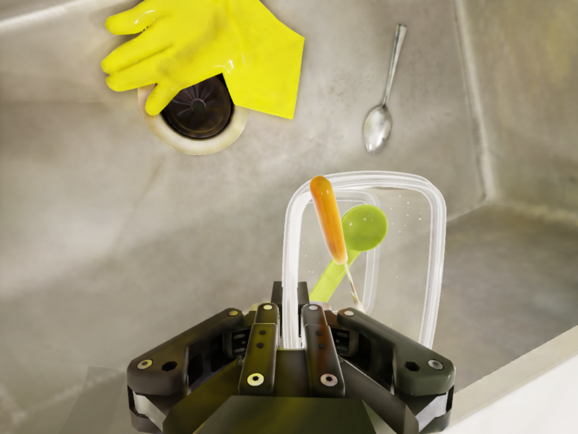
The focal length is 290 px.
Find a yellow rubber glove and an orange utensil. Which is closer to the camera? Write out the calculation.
Yellow rubber glove: pixel (201, 51), depth ≈ 32.1 cm
Orange utensil: pixel (335, 247), depth ≈ 19.1 cm
Depths: 19.1 < 32.1
Closer to the camera: orange utensil
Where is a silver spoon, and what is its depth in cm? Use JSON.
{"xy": [379, 138], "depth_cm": 38.3}
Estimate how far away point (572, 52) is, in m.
0.29
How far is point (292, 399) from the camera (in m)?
0.07
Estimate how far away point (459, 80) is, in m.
0.40
